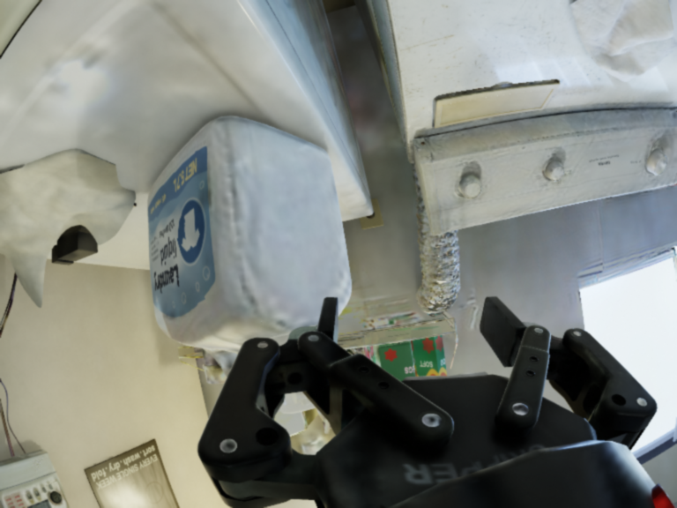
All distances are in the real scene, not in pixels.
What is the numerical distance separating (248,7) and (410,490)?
224 millimetres

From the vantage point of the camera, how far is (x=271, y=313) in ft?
0.739

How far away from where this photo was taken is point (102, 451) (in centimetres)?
54.9

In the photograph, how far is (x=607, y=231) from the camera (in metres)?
0.733

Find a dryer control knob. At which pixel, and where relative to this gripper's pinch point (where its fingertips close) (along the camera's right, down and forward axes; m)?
(467, 184), offset (0.184, -0.148, 0.328)

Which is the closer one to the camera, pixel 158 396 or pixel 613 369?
pixel 613 369

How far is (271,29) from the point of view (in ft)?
0.535

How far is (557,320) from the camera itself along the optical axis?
29.83 inches

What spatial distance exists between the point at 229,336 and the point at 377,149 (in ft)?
2.805

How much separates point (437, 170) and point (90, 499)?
3.750ft

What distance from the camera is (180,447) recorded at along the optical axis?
32.61 inches

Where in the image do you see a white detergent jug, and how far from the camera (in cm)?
(242, 252), 21.8 cm

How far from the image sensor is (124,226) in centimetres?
43.8

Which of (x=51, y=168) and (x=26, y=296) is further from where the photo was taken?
(x=26, y=296)

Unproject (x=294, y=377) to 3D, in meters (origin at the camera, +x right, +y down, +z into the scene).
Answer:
(-0.016, 0.046, 0.109)

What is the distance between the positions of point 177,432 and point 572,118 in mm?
1397

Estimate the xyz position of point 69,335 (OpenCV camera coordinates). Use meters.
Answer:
(-0.704, 0.213, 0.573)

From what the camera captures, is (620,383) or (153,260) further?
(153,260)

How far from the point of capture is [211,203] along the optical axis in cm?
22.3
